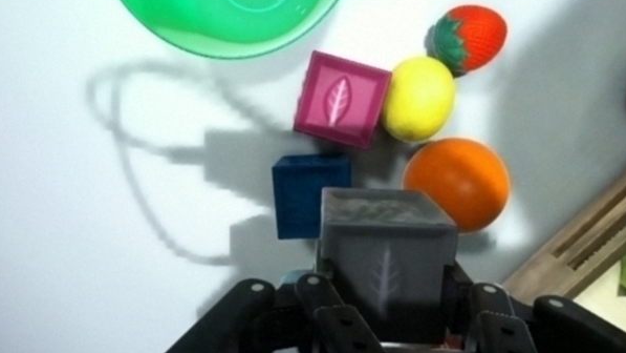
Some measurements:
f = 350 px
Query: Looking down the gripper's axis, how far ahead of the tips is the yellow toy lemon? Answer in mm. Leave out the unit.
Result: 83
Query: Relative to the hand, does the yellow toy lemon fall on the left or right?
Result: right
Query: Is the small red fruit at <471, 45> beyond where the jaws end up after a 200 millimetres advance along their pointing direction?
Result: no
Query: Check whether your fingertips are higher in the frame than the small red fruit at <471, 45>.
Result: no
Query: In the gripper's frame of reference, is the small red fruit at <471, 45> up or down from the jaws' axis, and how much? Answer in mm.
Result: 109 up
